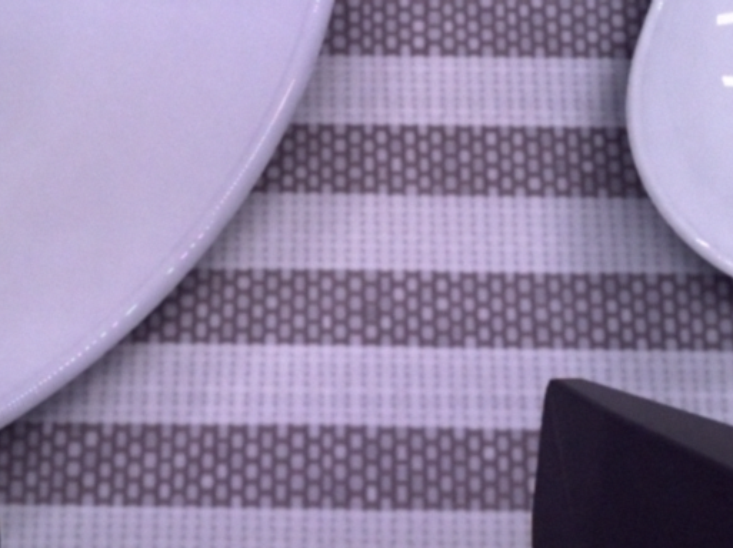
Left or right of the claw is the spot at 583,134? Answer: Right
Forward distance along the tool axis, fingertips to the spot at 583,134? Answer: 0.098 m
